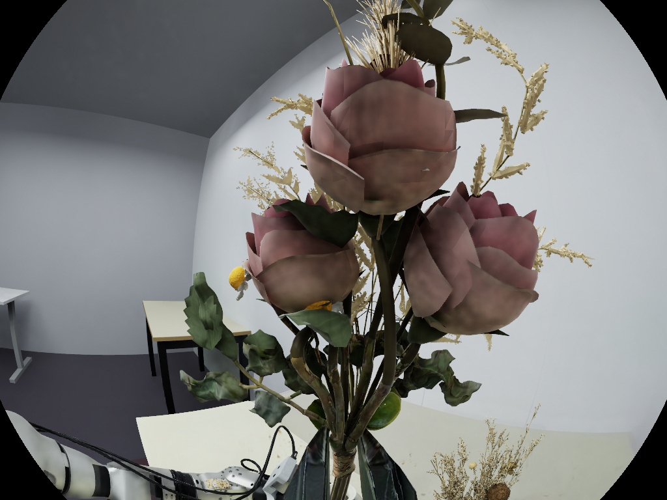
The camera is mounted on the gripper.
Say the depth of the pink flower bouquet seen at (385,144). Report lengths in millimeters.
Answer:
41 millimetres
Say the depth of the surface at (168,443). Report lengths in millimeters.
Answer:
386 millimetres
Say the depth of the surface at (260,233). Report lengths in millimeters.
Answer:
74 millimetres
